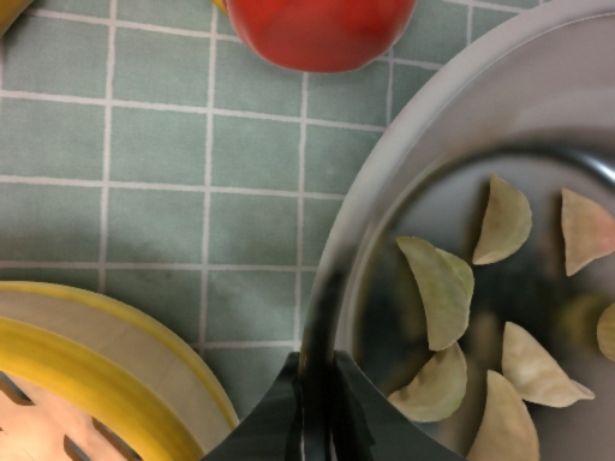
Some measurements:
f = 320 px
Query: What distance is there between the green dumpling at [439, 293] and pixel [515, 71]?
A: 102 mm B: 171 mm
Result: A
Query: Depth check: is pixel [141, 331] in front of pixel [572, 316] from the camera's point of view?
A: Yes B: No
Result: A
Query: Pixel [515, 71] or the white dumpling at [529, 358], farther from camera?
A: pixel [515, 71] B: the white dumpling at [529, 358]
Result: B
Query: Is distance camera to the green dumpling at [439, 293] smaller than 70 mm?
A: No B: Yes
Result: A
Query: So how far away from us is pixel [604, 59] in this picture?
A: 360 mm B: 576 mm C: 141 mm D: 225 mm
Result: C
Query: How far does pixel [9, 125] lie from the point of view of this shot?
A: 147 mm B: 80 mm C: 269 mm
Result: A
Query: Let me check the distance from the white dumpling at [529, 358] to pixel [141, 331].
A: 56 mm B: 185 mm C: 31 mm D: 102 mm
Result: B
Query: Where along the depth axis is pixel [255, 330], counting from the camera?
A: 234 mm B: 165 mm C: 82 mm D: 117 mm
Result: B
